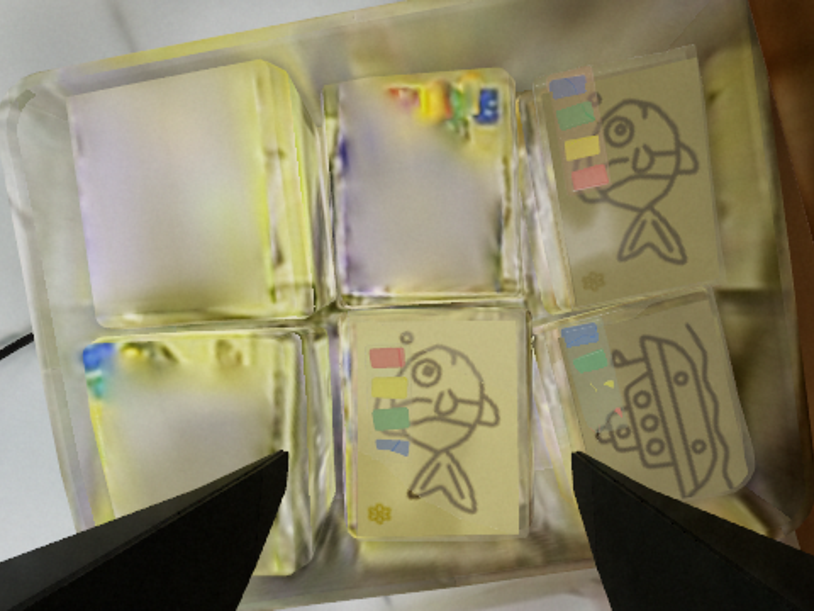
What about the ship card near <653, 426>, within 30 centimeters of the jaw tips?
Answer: yep
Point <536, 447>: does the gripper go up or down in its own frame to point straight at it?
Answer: down
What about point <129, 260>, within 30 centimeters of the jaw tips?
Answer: yep
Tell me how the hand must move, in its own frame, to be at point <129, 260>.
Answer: left by 15.1 centimeters, up by 8.8 centimeters, forward by 5.0 centimeters
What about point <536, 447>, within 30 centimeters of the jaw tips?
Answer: yep
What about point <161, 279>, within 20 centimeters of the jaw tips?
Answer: yep
